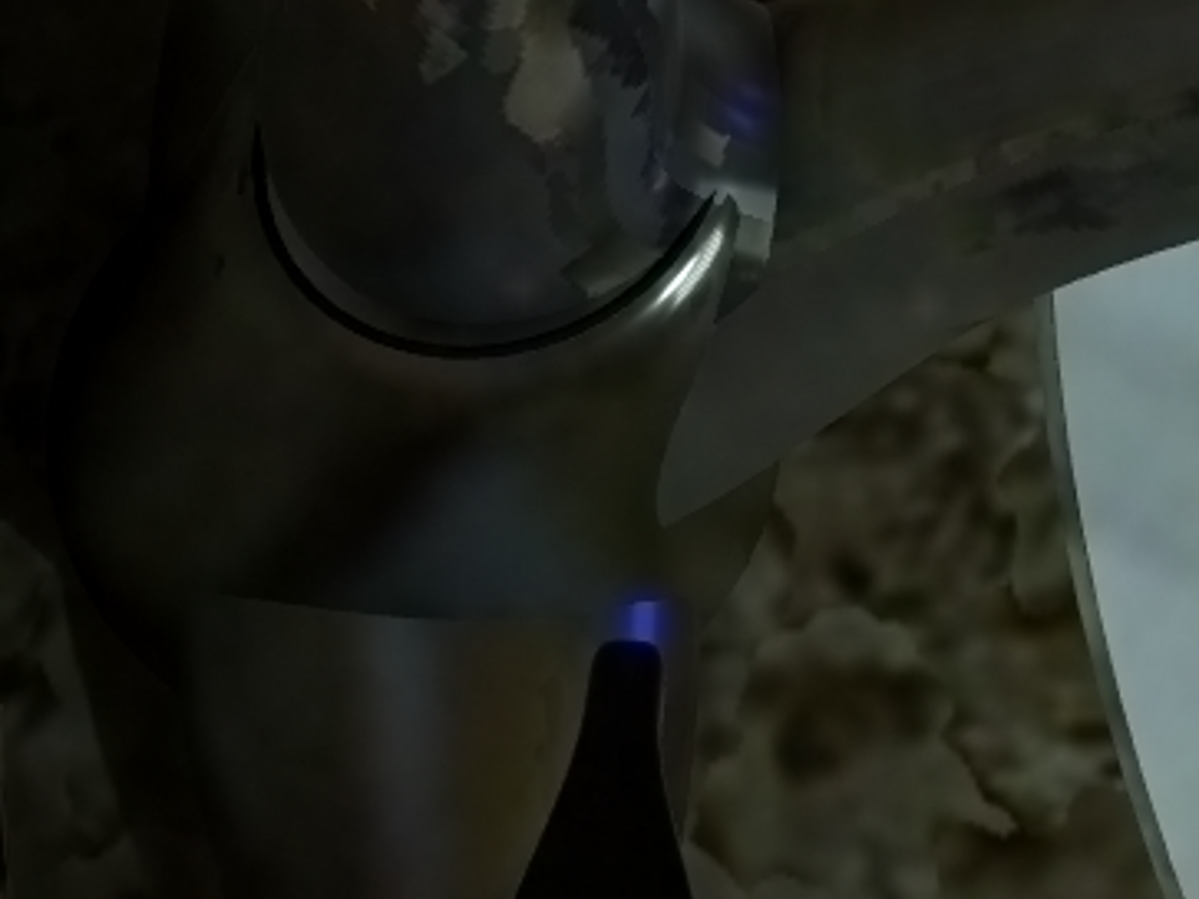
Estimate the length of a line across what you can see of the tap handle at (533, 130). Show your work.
Actual size ≈ 4.8 cm
Edge pixels: (261, 130), (782, 130)
Size in the image = 782 - 261 = 521 px
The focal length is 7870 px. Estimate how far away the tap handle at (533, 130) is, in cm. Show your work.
Distance from the camera = focal length · actual size / size in the image = 7870 · 4.8 / 521 = 72.5 cm
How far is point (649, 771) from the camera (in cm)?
56.2
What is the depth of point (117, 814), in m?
0.760
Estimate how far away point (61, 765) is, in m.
0.761
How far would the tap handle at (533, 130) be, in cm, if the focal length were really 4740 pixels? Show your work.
Distance from the camera = focal length · actual size / size in the image = 4740 · 4.8 / 521 = 43.7 cm
